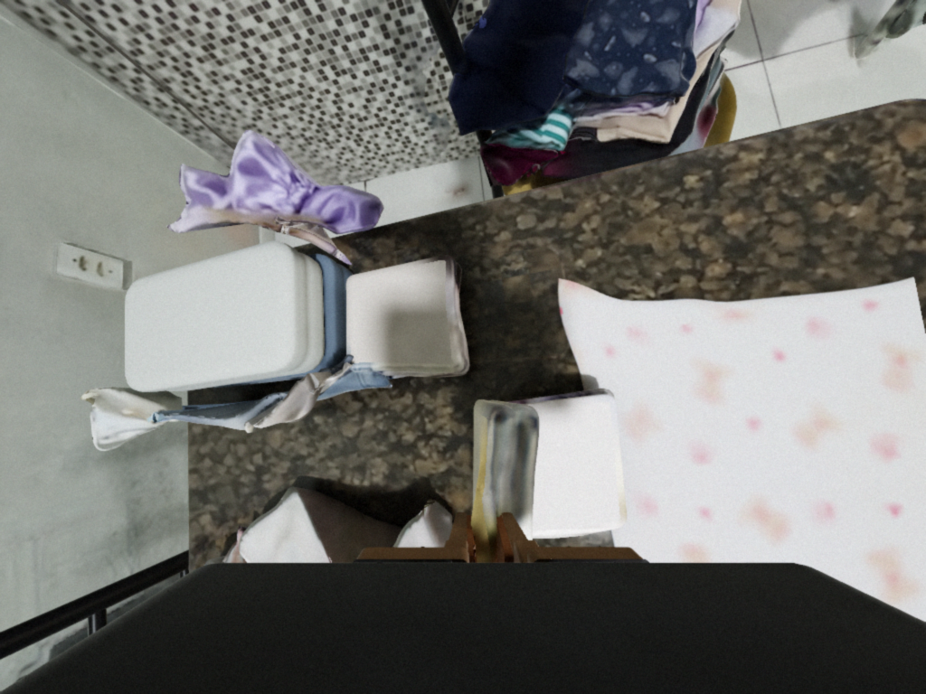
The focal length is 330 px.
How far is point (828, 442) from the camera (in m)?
0.254
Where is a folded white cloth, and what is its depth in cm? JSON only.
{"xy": [516, 444], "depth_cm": 14.9}
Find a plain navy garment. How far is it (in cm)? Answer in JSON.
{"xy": [514, 84], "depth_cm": 42.2}
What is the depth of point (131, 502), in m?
0.777
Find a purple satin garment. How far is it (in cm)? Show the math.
Position in the image: (260, 168)
Opposite edges: (179, 175), (381, 212)
Apparent size = √((381 − 179)² + (212 − 175)²) = 205 px
True size ≈ 15.8 cm
Depth = focal length × true size ÷ apparent size = 330 × 15.8 ÷ 205 = 25.4 cm
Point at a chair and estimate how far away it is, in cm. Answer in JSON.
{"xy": [443, 29], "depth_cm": 39.8}
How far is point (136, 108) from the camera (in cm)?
90.0
